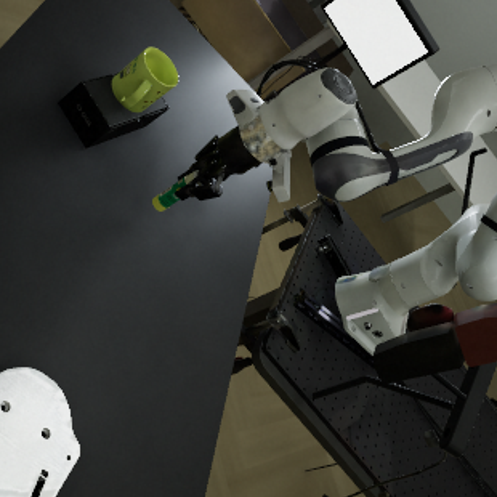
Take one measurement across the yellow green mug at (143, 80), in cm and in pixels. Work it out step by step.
Real size ≈ 12.7 cm
Endpoints: (118, 101), (170, 59)
Size in pixels = √((170 - 118)² + (101 - 59)²) = 67 px
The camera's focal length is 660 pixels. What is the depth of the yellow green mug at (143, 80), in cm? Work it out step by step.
Distance from the camera = focal length × real size / size in pixels = 660 × 12.7 / 67 = 125.1 cm
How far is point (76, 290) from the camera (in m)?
1.058
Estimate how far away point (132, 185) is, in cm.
127.1
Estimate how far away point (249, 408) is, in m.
2.360
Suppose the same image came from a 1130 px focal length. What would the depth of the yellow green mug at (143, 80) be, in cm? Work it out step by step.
Distance from the camera = focal length × real size / size in pixels = 1130 × 12.7 / 67 = 214.2 cm
